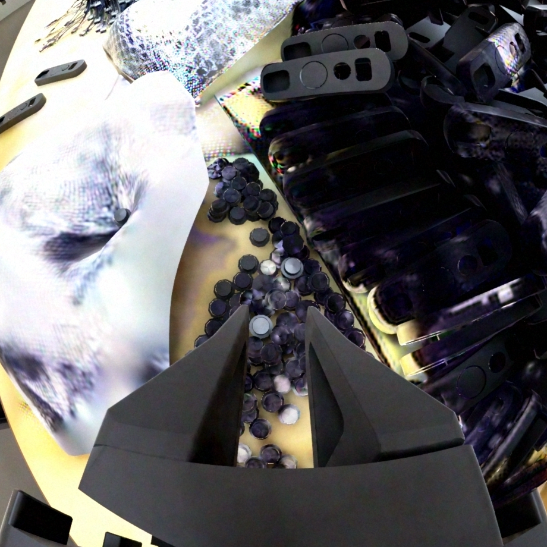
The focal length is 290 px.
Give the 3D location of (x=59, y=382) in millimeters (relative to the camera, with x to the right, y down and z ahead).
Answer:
(-121, 61, 122)

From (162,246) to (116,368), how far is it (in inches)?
2.72

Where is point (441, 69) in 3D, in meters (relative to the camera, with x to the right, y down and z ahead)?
(0.093, -0.114, 0.112)

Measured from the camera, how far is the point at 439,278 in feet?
0.432

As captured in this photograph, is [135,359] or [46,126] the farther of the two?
[46,126]

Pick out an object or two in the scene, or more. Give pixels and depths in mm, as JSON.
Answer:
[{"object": "short black cylinder", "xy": [266, 207], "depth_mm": 171}, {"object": "small grey disc", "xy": [255, 325], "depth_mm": 153}, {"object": "dark housing", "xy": [324, 82], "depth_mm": 147}]

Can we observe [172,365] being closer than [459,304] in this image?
Yes

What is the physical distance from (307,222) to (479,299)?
99 millimetres

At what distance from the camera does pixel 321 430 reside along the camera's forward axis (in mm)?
87

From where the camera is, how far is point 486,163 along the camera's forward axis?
11.5cm

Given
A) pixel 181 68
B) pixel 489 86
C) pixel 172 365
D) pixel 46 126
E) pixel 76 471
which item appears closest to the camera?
pixel 172 365

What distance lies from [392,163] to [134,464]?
0.169 m

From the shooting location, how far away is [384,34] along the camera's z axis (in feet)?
0.449

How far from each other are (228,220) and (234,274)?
36 millimetres

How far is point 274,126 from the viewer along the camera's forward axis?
0.180 metres

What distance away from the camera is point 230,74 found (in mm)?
197

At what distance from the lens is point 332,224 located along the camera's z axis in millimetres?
146

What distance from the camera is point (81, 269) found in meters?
0.120
